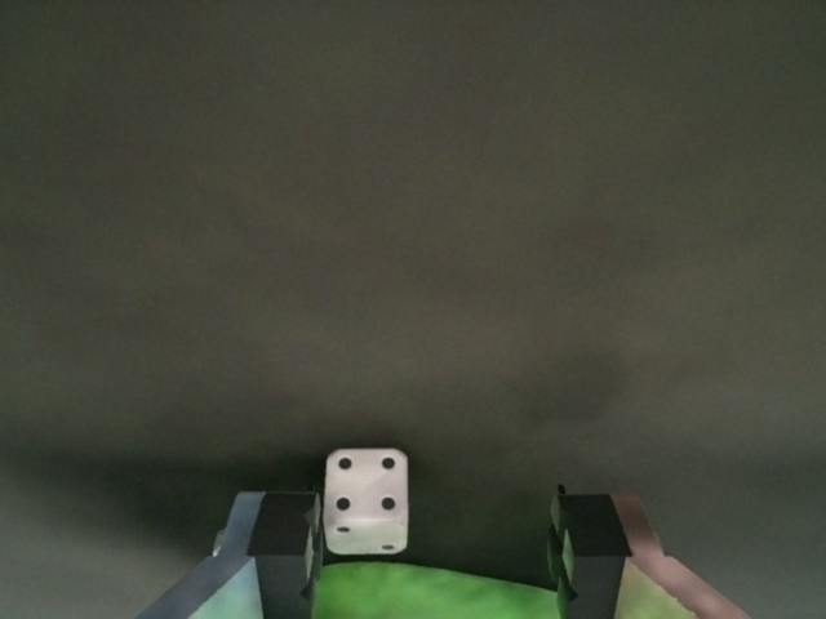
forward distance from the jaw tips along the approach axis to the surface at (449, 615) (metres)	0.020
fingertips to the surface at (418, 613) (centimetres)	5.2
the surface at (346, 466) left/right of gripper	left
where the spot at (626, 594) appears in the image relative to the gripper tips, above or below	below
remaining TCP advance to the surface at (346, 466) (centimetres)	0.7
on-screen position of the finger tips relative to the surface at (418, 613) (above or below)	above
